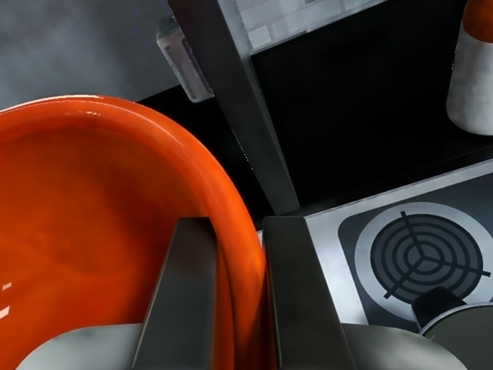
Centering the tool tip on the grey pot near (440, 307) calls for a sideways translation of 14 cm right.
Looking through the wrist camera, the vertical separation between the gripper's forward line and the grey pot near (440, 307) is 13 cm down.
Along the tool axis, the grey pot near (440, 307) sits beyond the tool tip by 17 cm.
